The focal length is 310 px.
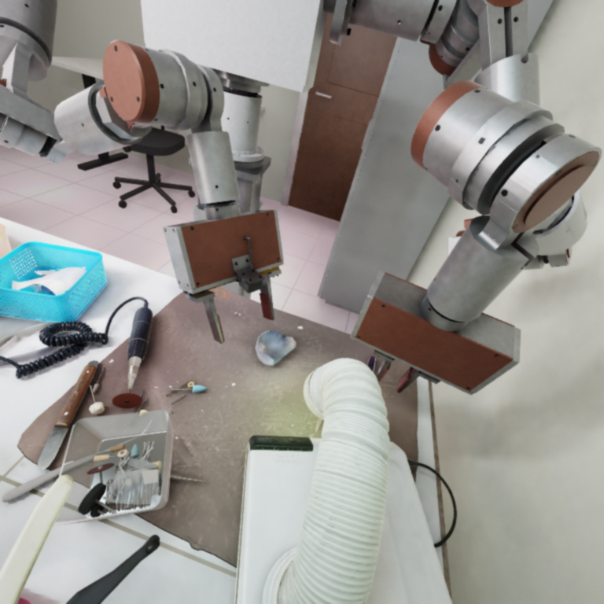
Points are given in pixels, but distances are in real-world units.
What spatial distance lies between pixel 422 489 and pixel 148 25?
0.84 meters

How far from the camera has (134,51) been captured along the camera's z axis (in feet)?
0.90

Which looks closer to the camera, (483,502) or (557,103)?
(483,502)

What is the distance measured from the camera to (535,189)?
180 mm

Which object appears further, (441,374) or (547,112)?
(441,374)

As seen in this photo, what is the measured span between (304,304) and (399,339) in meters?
1.59

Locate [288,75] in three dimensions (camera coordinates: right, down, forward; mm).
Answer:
(-24, -389, 525)

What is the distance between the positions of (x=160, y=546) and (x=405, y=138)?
4.974 feet

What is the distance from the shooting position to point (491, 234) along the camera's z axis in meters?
0.22

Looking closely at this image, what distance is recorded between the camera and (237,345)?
1.766 ft

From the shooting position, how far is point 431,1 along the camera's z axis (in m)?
0.47

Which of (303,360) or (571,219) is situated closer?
(571,219)

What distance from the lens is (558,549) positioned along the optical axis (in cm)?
43.0

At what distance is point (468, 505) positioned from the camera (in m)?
0.64

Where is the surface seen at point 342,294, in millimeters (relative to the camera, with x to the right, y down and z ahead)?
(250, -46, 1885)

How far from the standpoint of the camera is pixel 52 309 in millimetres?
476

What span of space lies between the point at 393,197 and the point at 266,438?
54.52 inches
